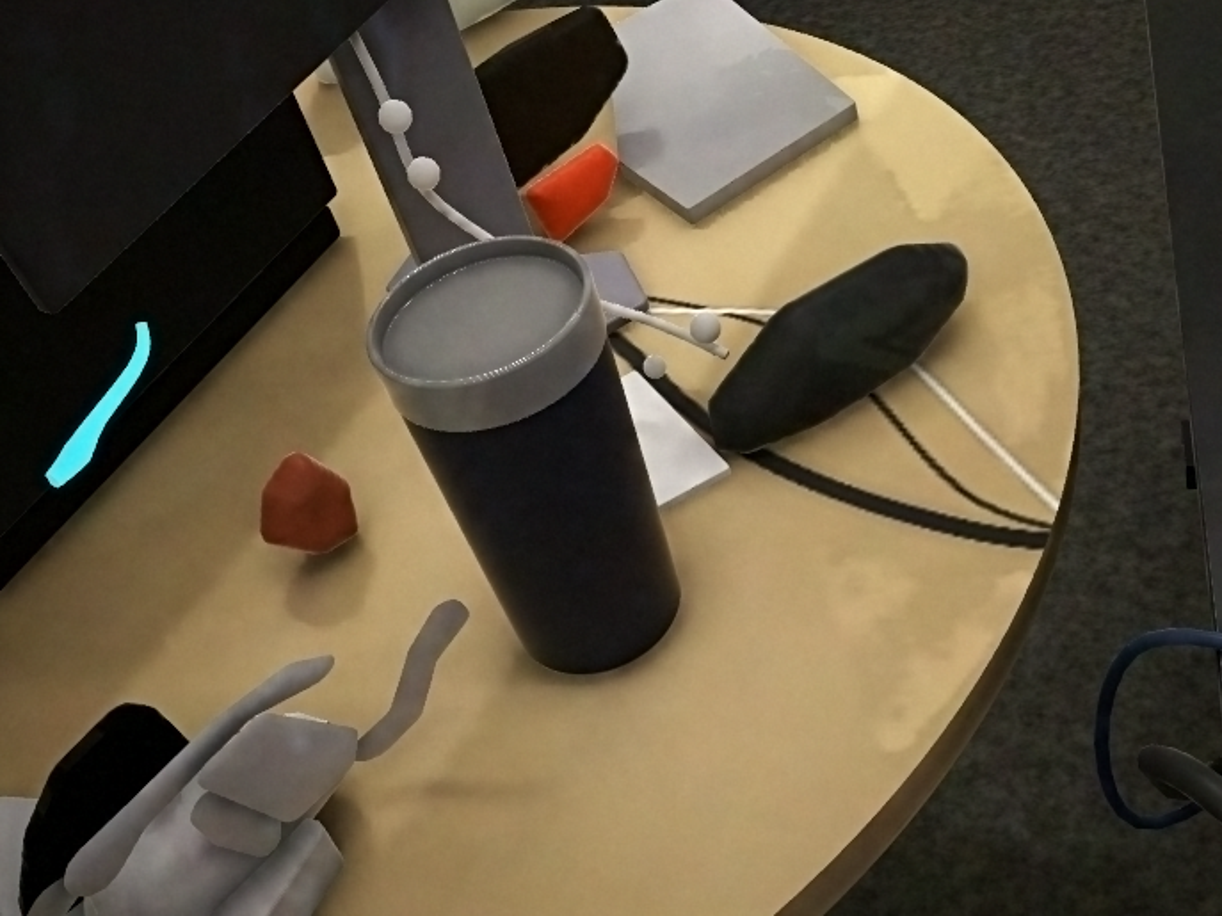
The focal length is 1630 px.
(1) How far apart are the grey square slab at pixel <678, 86> and the tumbler at pixel <504, 306> in real space, point to point (inches)? Answer in a sentence.
Solution: As the crow flies, the grey square slab at pixel <678, 86> to the tumbler at pixel <504, 306> is 17.7 in.
(2) Not the length, the width: how wide is the tumbler at pixel <504, 306> (inches)? Answer in a sentence.
Solution: The span of the tumbler at pixel <504, 306> from edge to edge is 3.2 in.
(3) To grasp the orange-red block at pixel <575, 191>, what opening width is needed (inches)? Answer in a sentence.
Solution: Side to side, the width of the orange-red block at pixel <575, 191> is about 1.4 in.
(4) The tumbler at pixel <504, 306> — real length (inches)? Answer in a sentence.
Solution: Tip to tip, the tumbler at pixel <504, 306> measures about 7.5 in.
(5) Tell me the actual length of the black pouch at pixel <842, 328>. Report lengths in inches. Answer in a sentence.
Solution: A ruler laid along the black pouch at pixel <842, 328> would read about 5.8 in.
